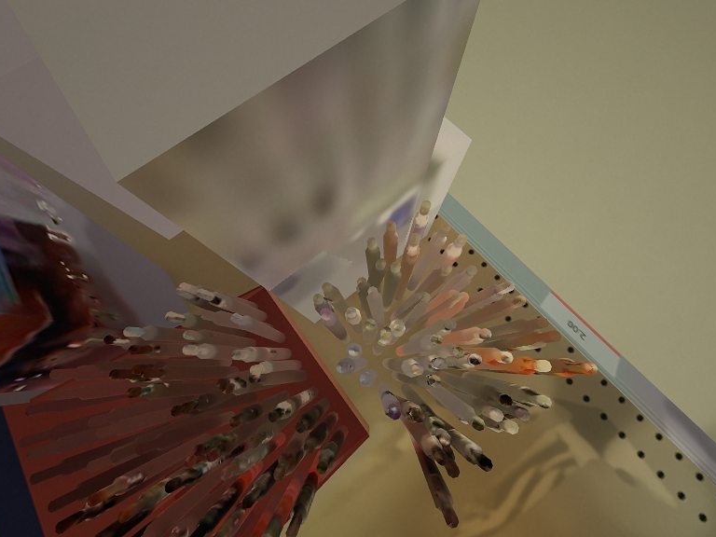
(1) Depth of the spot at pixel x=387, y=27 from the viewer? Tell me briefly.
Solution: 7.5 centimeters from the camera.
(2) How far is the spot at pixel x=406, y=94 from me, looking through this camera? Answer in a sentence.
Solution: It's roughly 10.2 centimeters from the lens.
(3) How far is the spot at pixel x=192, y=351 from where the picture was taken? Tell me briefly.
Solution: Somewhere near 15.8 centimeters.
